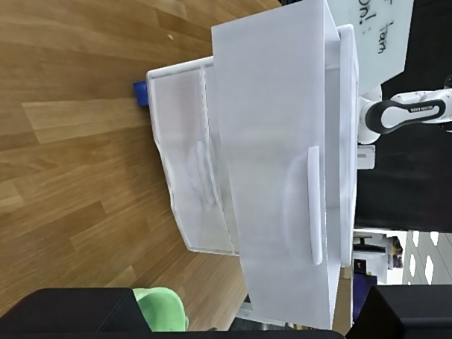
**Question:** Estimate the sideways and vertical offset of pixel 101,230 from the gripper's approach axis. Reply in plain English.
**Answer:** To center pixel 101,230 on the tool axis, the gripper moves 19.9 cm to the left and 3.2 cm down.

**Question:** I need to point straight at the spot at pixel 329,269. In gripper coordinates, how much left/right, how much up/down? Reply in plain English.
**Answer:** Shift 9.5 cm to the right and 6.5 cm down.

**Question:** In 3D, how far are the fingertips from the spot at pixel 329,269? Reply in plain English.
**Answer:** About 18.5 cm from the spot at pixel 329,269.

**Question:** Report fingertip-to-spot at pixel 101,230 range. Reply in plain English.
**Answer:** I estimate 27.8 cm.

